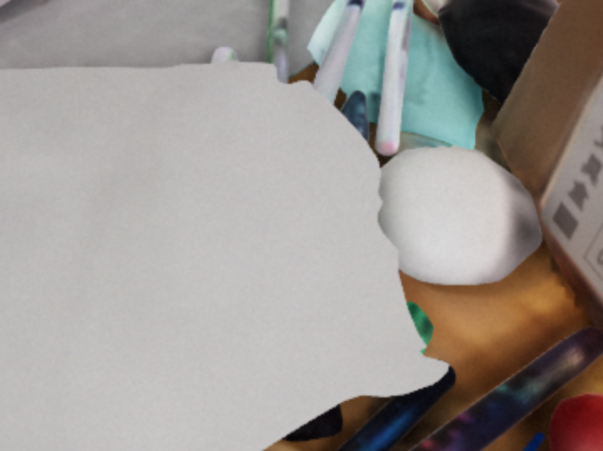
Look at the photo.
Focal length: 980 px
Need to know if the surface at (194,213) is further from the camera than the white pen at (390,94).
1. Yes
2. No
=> 2
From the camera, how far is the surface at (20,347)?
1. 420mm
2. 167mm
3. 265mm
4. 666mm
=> 3
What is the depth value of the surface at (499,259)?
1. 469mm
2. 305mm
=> 2
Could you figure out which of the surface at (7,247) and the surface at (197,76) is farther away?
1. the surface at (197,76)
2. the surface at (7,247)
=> 1
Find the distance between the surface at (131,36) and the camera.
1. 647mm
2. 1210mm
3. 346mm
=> 3
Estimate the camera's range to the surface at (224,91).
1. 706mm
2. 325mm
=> 2
